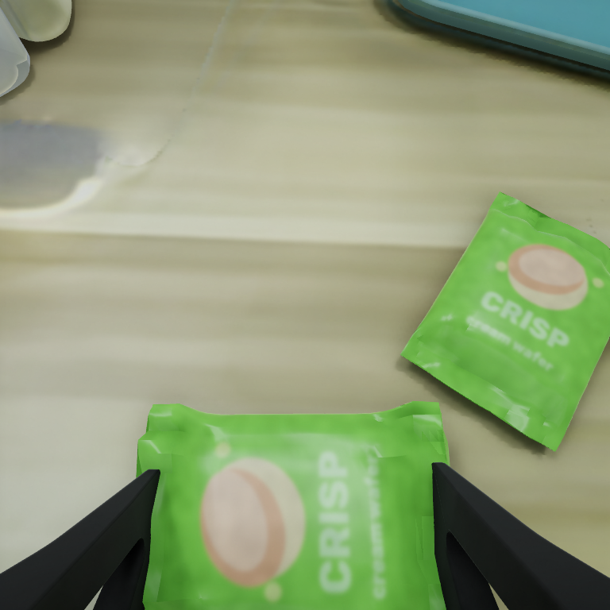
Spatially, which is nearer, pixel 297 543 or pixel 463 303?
pixel 297 543

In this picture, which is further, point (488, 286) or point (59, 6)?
point (59, 6)

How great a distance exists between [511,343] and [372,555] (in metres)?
0.073

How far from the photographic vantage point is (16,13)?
0.578 feet

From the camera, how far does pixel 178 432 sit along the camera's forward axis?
0.363 feet

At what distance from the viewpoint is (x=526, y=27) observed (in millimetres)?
182

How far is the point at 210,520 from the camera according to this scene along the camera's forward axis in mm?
96

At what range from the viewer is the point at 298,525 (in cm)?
9.5

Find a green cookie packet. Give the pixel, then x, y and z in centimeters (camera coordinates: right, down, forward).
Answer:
(499, 353), at (5.7, 1.4, 13.1)

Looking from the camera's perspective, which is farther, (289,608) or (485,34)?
(485,34)

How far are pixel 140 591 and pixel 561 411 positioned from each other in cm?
11.6

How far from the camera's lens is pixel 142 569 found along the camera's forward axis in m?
0.095

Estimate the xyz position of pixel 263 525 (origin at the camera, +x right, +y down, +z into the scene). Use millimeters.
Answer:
(-9, 46, 95)

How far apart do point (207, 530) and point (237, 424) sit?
0.075 feet

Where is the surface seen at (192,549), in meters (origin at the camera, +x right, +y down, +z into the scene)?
(-0.024, 0.051, 0.094)

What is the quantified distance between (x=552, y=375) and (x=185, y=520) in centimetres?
10.5

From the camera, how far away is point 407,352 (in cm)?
13.7

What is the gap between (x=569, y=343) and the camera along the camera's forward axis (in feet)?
0.433
